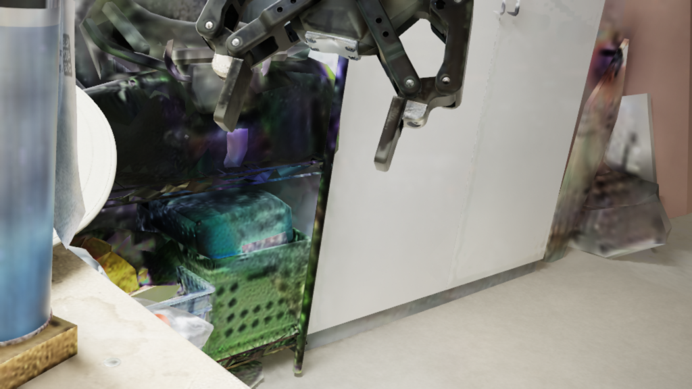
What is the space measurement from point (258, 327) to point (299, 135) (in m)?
0.517

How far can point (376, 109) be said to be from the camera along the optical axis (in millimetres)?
2055

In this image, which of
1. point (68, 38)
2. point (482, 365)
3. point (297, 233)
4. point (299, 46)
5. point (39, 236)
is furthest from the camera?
point (482, 365)

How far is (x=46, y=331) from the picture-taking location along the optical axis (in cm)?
41.3

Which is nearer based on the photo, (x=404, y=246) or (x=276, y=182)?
(x=276, y=182)

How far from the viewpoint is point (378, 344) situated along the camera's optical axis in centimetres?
232.0

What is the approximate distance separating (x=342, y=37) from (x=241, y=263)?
1.489 m

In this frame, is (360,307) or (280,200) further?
(360,307)

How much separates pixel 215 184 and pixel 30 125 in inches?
51.85

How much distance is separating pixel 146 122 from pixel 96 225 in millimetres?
684

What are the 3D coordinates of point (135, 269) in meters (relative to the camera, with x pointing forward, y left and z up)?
(1.825, 0.491, -0.176)

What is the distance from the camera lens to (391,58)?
0.419 m

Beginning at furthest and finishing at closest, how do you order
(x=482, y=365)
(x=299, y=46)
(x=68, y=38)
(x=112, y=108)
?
(x=482, y=365)
(x=299, y=46)
(x=112, y=108)
(x=68, y=38)

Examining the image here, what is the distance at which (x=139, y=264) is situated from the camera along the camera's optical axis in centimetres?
183.8

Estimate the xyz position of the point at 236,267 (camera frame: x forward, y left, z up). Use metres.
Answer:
(1.869, 0.261, -0.173)

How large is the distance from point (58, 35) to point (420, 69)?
1.800 m

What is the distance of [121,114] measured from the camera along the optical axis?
148.9cm

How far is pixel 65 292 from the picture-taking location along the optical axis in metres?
0.495

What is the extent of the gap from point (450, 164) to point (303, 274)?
61.0 centimetres

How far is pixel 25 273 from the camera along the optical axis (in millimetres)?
389

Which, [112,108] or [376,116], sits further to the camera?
[376,116]

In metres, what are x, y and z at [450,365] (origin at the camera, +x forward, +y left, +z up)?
(2.254, -0.301, -0.493)

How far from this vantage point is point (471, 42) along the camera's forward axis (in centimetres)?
223.2
